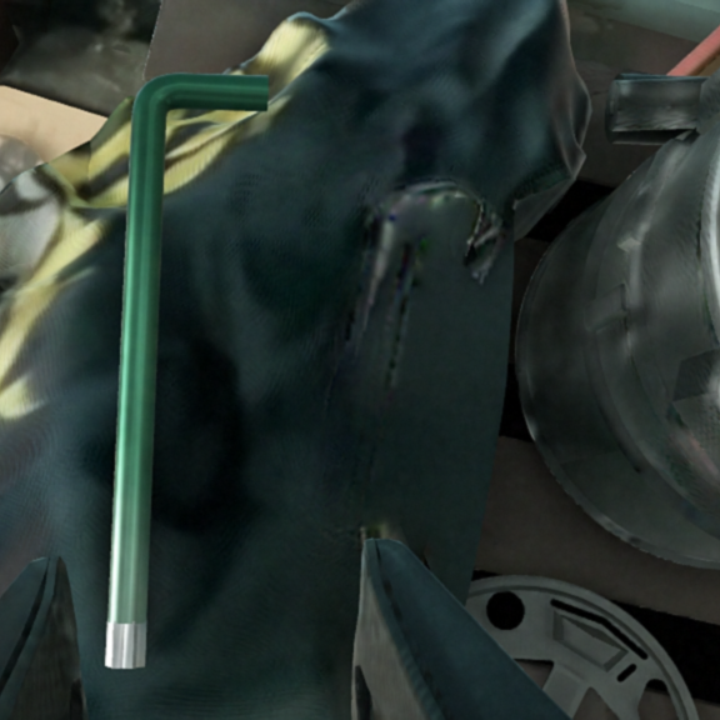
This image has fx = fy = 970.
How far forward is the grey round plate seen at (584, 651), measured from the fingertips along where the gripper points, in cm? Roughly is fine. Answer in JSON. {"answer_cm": 10}
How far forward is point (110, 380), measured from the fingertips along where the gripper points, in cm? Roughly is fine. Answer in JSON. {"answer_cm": 12}
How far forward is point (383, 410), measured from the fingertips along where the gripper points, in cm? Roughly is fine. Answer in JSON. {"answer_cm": 11}
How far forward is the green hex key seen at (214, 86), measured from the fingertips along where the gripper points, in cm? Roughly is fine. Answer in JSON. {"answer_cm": 15}
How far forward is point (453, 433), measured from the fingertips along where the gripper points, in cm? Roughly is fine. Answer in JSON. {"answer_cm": 11}
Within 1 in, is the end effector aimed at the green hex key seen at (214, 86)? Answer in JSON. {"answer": true}
